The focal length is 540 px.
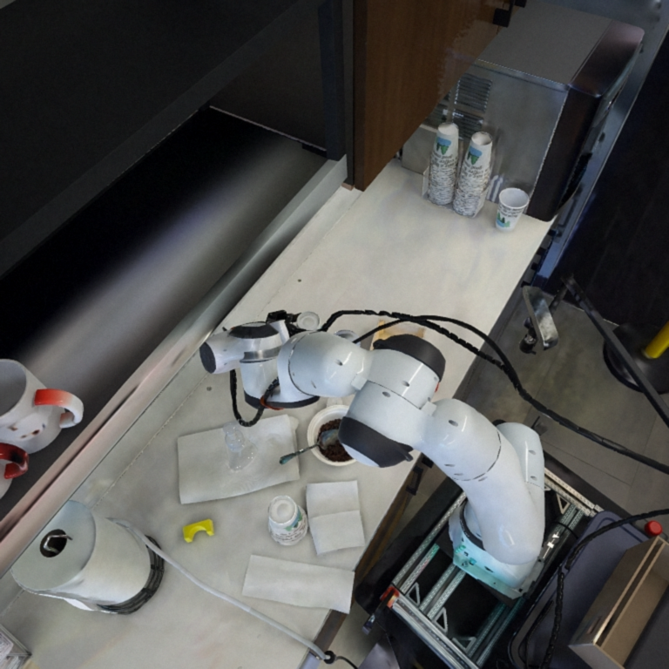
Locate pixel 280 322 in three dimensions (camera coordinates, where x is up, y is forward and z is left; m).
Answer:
(0.026, 1.211, 0.120)

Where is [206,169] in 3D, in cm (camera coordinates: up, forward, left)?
(28.2, 92.1, 21.9)

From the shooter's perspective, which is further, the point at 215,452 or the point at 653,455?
the point at 653,455

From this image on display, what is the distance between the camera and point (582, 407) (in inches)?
90.96

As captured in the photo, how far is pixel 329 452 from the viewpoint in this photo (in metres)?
1.316

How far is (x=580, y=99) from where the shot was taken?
139.2 cm

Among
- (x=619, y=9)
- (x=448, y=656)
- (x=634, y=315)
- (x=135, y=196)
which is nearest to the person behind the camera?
(x=135, y=196)

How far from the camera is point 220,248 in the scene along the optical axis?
0.821 m

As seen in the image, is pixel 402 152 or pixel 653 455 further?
pixel 653 455

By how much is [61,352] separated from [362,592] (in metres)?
0.890

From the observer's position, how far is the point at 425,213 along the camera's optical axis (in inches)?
69.87

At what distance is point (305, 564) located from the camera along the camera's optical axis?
1196 mm

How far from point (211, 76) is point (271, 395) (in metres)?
0.636

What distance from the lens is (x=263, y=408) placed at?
1106 millimetres

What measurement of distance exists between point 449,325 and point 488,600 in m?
0.702

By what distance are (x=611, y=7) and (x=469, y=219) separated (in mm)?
742

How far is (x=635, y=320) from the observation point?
2.541m
